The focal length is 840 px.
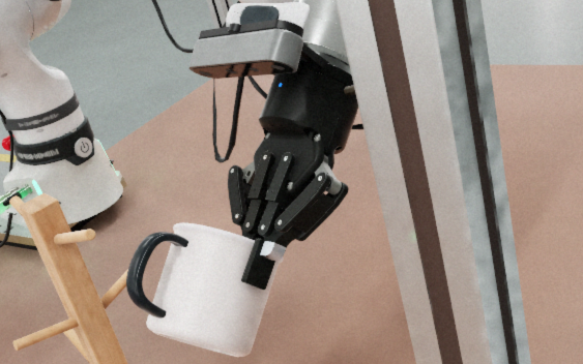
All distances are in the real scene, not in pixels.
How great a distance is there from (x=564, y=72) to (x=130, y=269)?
1112mm

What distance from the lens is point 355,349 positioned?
0.995 metres

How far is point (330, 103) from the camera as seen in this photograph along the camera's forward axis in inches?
26.46

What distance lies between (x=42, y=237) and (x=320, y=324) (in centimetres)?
43.7

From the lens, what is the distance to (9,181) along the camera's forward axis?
143.6 centimetres

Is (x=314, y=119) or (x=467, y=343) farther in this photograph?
(x=314, y=119)

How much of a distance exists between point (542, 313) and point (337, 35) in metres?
0.470

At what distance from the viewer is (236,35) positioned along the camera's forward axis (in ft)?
2.150

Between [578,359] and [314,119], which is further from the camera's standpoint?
[578,359]

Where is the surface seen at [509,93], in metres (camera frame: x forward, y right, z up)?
(1.511, 0.397, 0.161)

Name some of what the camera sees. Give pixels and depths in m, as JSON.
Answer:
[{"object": "white cup", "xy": [191, 279], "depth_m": 0.665}]

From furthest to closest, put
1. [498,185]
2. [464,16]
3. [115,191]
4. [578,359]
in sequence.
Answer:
[115,191] > [578,359] > [498,185] > [464,16]

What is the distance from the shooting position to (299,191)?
67.1 cm

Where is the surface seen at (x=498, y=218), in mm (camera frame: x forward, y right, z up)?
(347, 87, -15)

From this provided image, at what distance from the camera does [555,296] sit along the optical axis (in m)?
0.985

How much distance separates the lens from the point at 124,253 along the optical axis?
1.337 m

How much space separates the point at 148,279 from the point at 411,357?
0.457 metres

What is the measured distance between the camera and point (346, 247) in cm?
119.4
